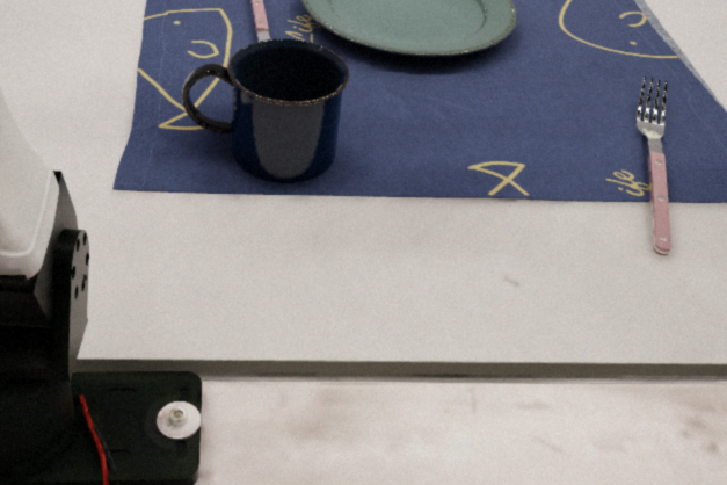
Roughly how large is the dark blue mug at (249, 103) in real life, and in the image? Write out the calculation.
Actual span: about 12.3 cm
Opposite edges: (182, 92), (339, 120)
Span in pixels = sqrt((339 - 182)^2 + (120 - 92)^2) = 159 px
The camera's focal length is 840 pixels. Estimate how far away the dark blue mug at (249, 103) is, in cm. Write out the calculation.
Depth = focal length * actual span / span in pixels = 840 * 12.3 / 159 = 65.0 cm
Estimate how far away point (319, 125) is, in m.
0.63
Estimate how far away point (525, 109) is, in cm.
76.3
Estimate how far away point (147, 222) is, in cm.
61.8
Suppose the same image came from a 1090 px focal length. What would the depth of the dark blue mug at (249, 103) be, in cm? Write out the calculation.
Depth = focal length * actual span / span in pixels = 1090 * 12.3 / 159 = 84.3 cm
